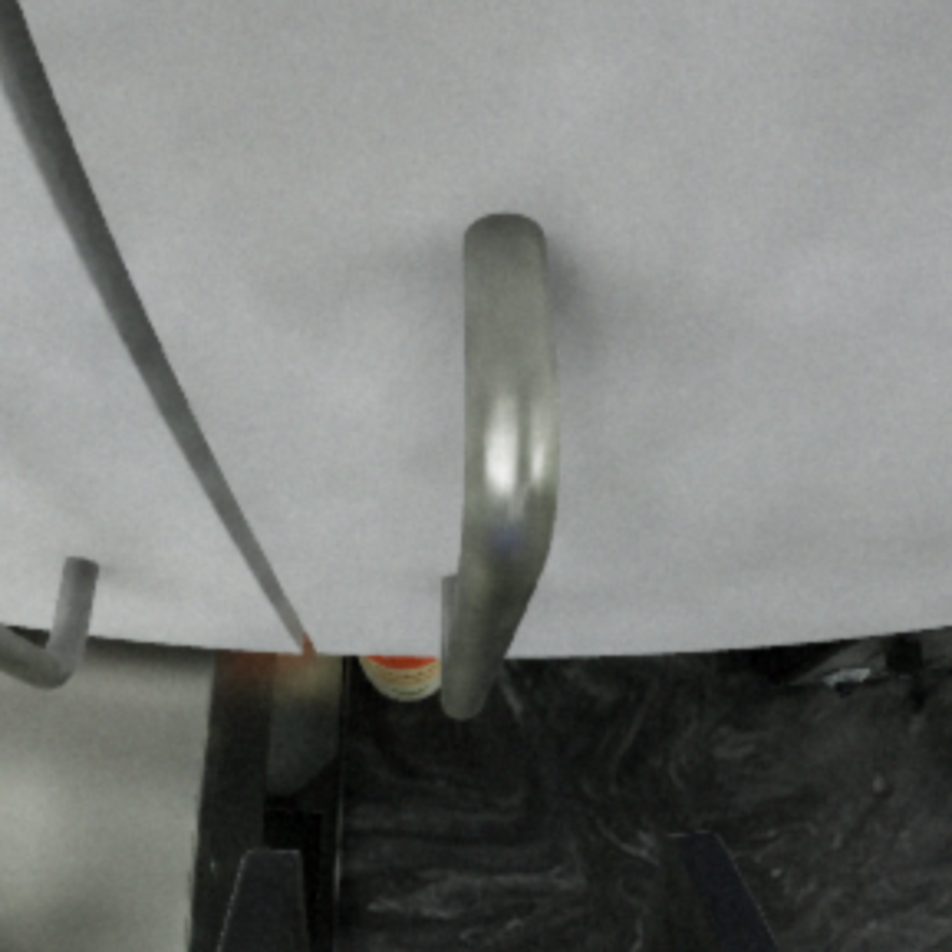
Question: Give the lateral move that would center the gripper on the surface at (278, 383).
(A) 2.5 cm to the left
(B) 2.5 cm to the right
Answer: A

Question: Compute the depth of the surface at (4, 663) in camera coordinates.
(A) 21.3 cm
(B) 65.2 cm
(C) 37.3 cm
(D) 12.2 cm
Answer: D

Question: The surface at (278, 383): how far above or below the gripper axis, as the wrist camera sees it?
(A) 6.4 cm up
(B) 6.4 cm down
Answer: A

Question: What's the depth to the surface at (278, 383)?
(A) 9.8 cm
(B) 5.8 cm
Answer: A

